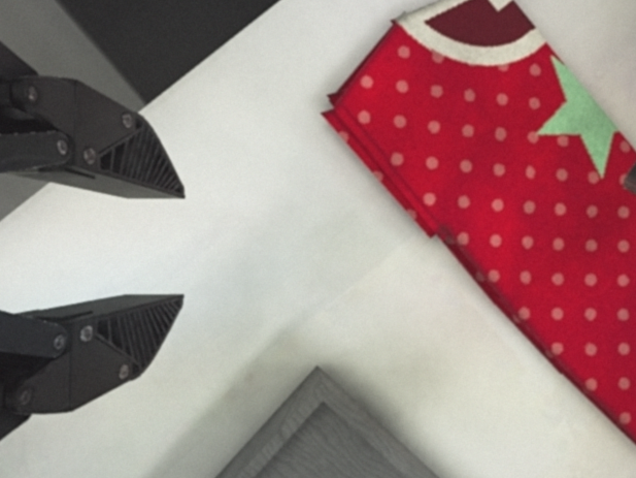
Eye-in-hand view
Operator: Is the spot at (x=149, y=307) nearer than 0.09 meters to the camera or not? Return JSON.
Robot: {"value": false}
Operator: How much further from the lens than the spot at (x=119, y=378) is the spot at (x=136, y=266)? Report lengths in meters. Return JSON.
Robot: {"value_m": 0.18}
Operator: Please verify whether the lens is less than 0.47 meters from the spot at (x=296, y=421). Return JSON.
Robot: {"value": true}
